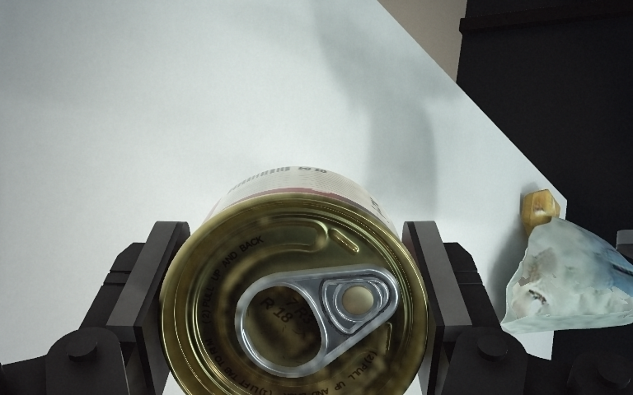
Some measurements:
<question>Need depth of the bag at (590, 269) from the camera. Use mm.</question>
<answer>About 806 mm</answer>
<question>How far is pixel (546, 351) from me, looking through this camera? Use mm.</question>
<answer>About 1047 mm</answer>
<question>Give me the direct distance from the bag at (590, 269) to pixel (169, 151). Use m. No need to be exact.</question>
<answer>About 0.66 m</answer>
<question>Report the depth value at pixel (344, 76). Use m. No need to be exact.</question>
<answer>About 0.47 m</answer>
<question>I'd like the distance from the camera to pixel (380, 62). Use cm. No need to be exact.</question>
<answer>About 52 cm</answer>
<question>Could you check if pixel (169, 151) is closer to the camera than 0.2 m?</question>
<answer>No</answer>
